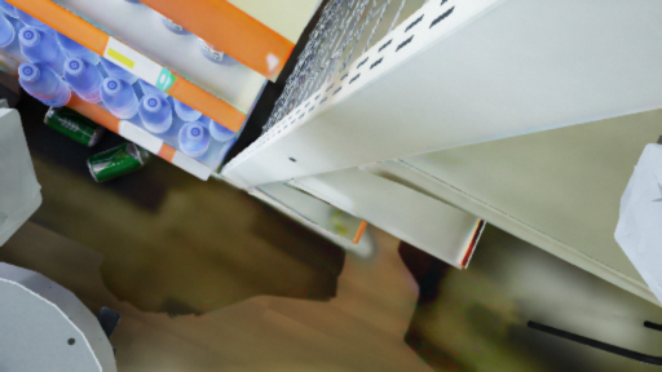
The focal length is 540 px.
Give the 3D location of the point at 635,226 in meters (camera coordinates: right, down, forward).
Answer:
(0.040, 0.005, 0.071)

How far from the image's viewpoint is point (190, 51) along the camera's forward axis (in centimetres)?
74.1

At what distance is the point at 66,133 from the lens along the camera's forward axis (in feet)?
3.951

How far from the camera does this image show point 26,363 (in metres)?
0.908

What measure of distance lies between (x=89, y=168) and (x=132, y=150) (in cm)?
9.9

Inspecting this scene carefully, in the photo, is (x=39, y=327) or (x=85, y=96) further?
(x=85, y=96)

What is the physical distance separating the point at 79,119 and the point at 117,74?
0.214 meters

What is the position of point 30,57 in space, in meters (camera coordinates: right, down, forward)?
(-0.551, -0.236, 0.986)

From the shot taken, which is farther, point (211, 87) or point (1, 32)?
point (1, 32)

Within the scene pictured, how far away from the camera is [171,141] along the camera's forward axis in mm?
1192

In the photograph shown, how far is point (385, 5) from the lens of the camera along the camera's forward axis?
47.2 centimetres

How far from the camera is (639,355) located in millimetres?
1210

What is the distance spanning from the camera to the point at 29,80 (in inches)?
37.04

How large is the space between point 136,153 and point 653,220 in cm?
126.5

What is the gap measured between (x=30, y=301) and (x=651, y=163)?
102.8 centimetres

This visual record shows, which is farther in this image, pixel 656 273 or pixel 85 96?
pixel 85 96

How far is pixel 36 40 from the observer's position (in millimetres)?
942
